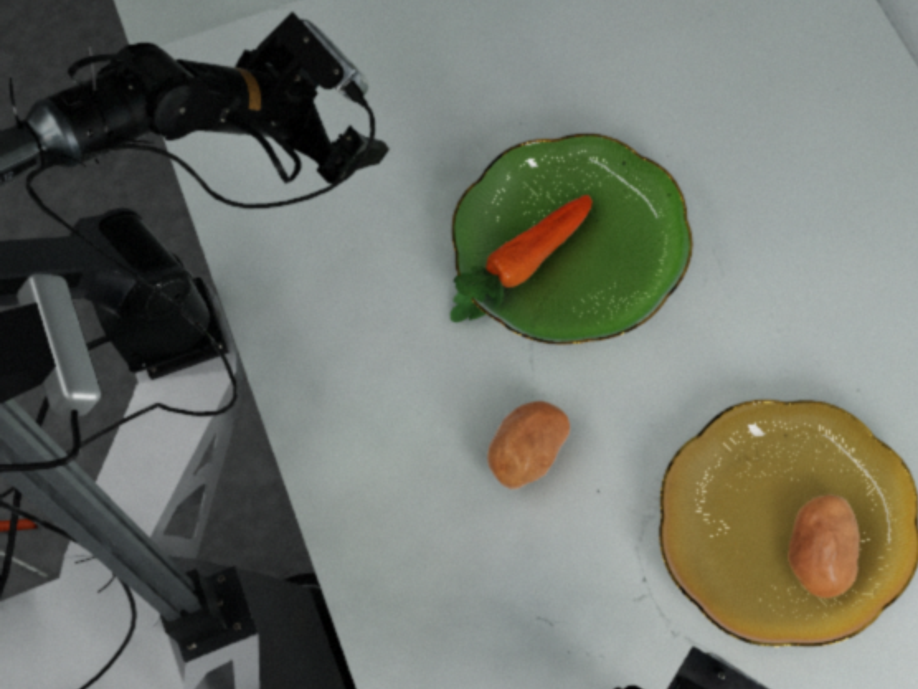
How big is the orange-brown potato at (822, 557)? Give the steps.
True size ~ 9.4 cm
Endpoints: (819, 596), (828, 494)
Size in the image = sqrt((828 - 819)**2 + (596 - 494)**2) = 102 px
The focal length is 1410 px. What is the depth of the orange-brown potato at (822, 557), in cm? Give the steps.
Distance = focal length * true size / size in the image = 1410 * 9.4 / 102 = 129.9 cm
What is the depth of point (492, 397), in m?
1.410
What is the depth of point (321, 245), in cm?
148.0
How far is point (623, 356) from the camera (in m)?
1.429
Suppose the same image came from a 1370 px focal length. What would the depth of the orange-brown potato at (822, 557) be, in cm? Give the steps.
Distance = focal length * true size / size in the image = 1370 * 9.4 / 102 = 126.3 cm
